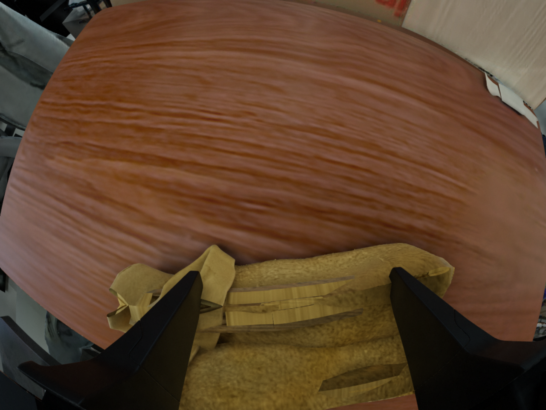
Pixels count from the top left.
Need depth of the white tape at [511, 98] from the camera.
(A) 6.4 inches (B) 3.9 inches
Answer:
A
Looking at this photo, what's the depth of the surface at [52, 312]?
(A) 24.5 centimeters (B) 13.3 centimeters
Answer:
B
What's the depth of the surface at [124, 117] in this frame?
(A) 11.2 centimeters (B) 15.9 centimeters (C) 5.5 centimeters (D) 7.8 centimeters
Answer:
B
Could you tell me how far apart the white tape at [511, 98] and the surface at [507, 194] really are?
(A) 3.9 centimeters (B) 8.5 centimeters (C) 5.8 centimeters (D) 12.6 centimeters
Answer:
D
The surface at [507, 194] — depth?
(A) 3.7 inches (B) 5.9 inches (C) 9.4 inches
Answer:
B
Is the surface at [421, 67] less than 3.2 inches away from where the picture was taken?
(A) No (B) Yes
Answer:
A
